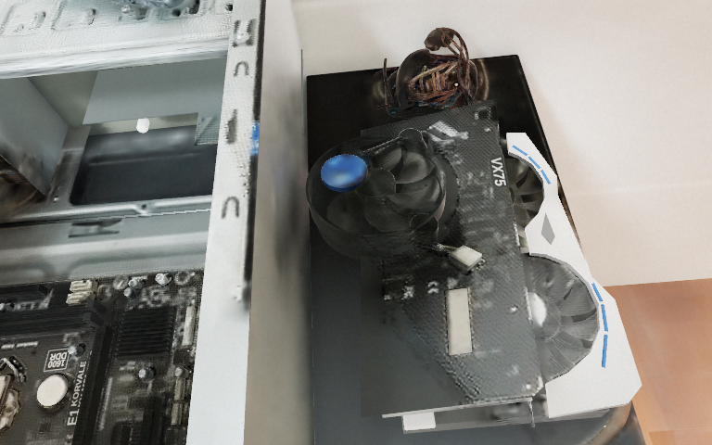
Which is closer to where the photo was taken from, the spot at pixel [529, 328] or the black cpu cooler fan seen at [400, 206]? the spot at pixel [529, 328]
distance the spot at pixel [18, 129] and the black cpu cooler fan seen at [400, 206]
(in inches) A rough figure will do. 13 in
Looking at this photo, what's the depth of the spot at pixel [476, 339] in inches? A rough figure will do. 10 in
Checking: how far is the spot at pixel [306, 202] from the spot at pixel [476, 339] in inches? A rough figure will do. 6 in
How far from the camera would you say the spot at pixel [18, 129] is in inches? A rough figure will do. 15 in
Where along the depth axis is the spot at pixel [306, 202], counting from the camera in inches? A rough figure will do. 14 in
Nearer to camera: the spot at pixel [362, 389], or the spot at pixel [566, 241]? the spot at pixel [362, 389]
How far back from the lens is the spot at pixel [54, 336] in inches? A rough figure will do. 13 in
